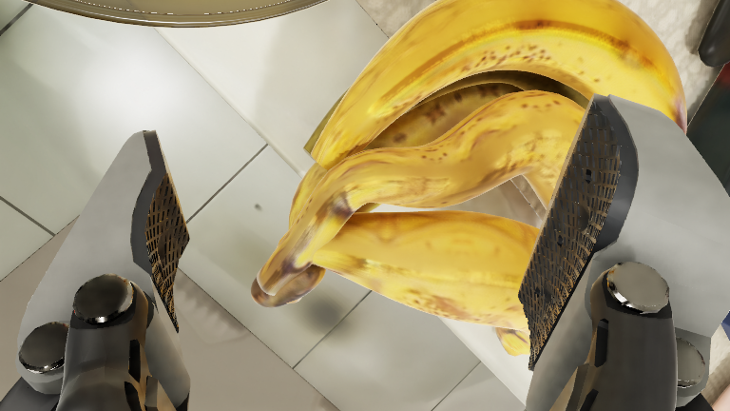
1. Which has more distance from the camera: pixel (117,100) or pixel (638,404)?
Pixel (117,100).
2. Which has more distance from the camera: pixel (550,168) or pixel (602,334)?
Pixel (550,168).
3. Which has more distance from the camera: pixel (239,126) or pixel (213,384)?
Pixel (213,384).
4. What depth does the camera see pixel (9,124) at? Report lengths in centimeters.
Approx. 104.4cm.
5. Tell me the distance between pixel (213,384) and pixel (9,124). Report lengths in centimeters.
Approx. 71.6cm.
